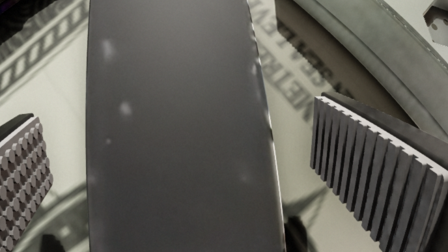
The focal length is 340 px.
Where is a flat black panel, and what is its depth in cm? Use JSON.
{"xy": [157, 172], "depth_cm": 11.6}
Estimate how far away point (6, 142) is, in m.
0.07
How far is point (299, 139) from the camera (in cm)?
12.4
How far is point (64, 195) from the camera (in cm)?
12.0
